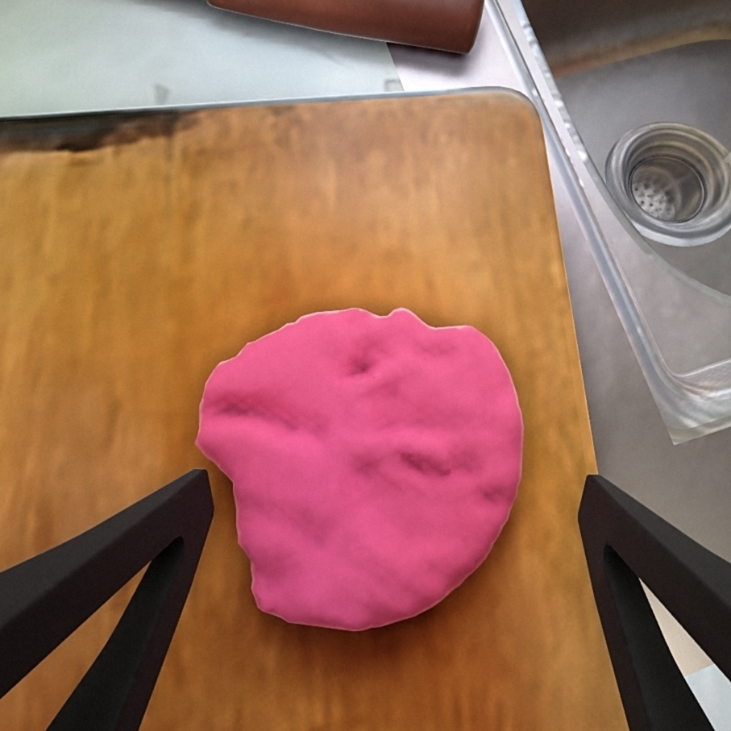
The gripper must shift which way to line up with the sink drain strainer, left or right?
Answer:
right
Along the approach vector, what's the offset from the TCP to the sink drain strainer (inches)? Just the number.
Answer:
14.6
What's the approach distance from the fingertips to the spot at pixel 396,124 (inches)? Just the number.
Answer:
3.7
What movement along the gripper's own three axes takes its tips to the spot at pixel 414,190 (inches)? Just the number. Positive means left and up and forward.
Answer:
[-0.1, +2.3, +3.1]
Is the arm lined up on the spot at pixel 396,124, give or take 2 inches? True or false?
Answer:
false
